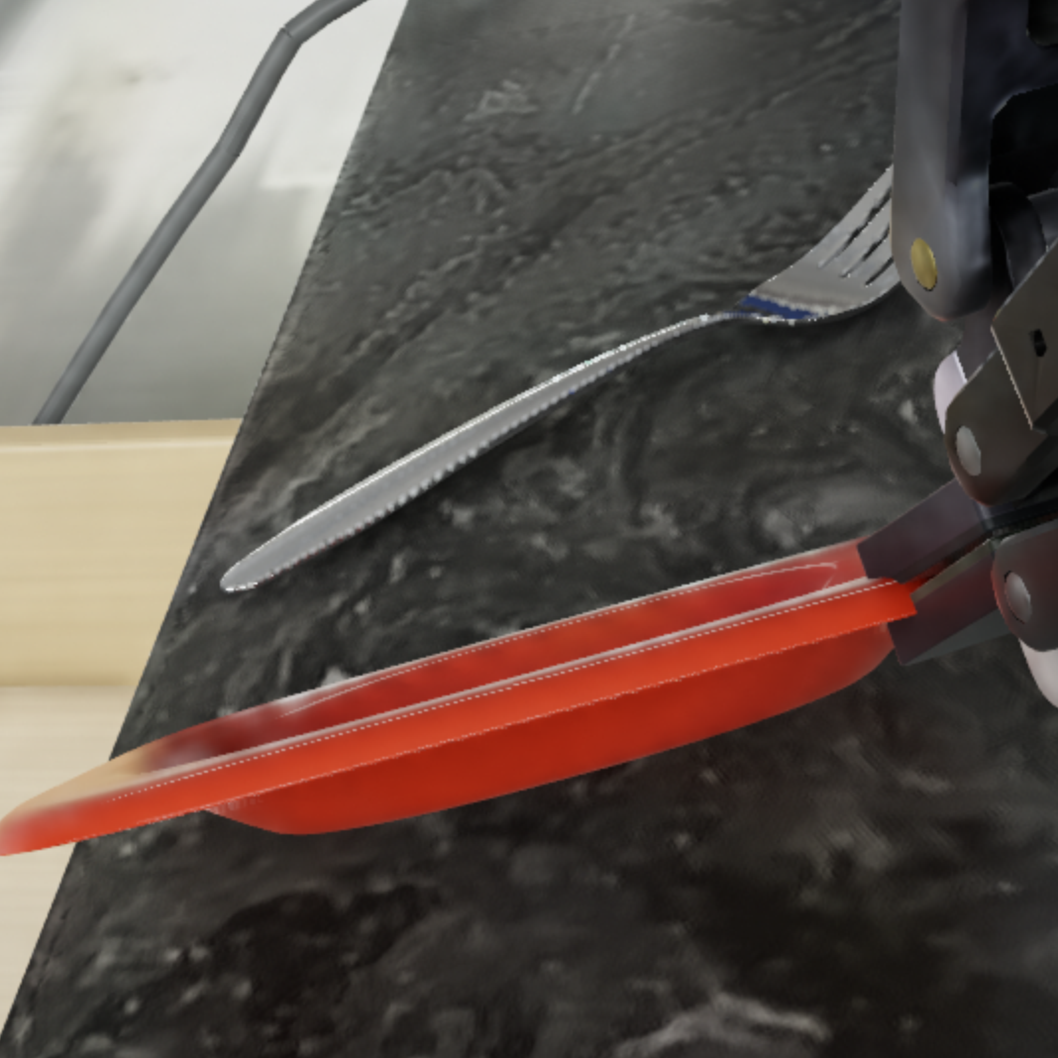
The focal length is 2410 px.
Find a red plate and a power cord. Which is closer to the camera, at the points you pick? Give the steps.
Red plate: at (825, 597), depth ≈ 27.4 cm
Power cord: at (105, 327), depth ≈ 71.8 cm
Compare the depths: 27.4 < 71.8
Answer: red plate
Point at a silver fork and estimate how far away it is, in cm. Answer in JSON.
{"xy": [789, 298], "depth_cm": 51.5}
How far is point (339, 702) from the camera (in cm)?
40.4
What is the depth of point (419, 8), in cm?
68.4
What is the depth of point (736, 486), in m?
0.464
